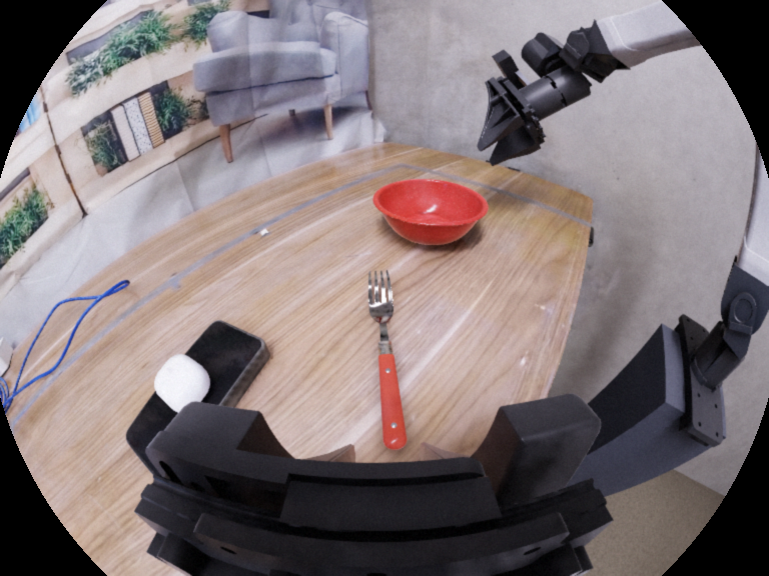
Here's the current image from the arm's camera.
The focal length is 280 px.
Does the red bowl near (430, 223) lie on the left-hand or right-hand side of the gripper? Right
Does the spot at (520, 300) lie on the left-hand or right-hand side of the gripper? Right
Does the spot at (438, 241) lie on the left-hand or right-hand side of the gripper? Right
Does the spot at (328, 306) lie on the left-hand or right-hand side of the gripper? Left
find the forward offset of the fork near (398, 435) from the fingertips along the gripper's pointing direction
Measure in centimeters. 3.3cm
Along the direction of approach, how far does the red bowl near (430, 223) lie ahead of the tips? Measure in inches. 8.4in
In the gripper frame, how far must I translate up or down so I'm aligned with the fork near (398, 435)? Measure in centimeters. Down by 2.3cm
